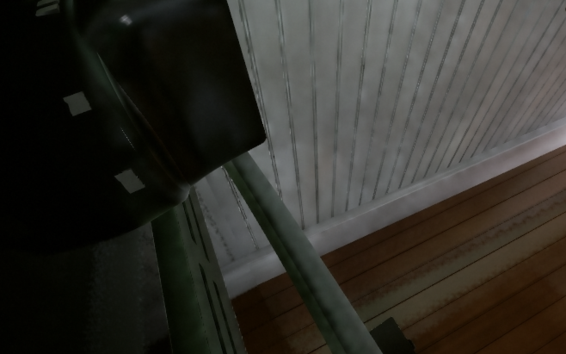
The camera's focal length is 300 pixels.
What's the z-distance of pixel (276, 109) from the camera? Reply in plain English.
Somewhere near 18.2 inches.
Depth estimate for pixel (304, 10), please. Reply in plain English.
Roughly 14.3 inches.
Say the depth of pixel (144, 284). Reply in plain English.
About 2.8 inches from the camera.
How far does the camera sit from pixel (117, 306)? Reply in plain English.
Looks like 2.2 inches.
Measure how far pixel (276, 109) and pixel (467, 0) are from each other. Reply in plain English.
Straight line: 13.5 inches.
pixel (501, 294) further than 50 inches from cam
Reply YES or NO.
NO.
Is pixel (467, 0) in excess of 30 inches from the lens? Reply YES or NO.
NO.
